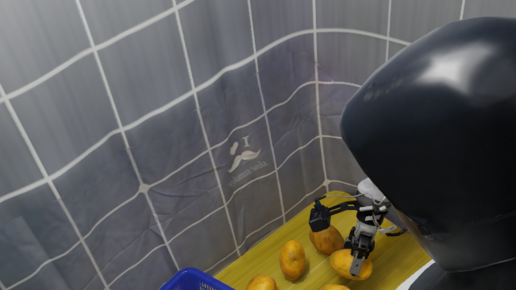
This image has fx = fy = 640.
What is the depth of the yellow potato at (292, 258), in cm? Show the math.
Real span ≈ 9.2 cm
Opposite edges: (292, 240), (292, 279)
Span in pixels = 279 - 240 = 39 px
Distance from the camera = focal length × real span / span in pixels = 640 × 9.2 / 39 = 151.0 cm
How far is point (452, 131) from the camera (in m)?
0.50
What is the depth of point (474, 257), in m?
0.58
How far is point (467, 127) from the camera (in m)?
0.49
